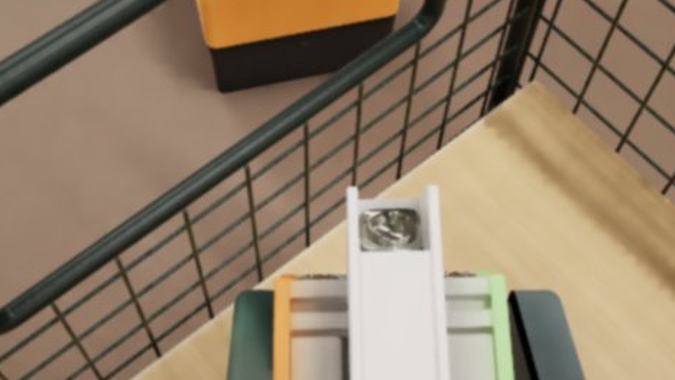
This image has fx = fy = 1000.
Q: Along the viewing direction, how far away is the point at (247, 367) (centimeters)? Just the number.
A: 12.2
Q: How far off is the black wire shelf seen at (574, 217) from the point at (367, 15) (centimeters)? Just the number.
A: 19.7
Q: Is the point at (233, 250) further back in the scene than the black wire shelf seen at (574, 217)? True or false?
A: true
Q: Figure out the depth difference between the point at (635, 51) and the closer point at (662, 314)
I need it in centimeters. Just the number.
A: 22.9
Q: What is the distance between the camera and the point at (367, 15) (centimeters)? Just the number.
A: 38.5
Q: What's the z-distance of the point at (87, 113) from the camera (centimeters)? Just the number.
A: 40.6
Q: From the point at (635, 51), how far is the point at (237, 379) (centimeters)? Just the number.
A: 34.4
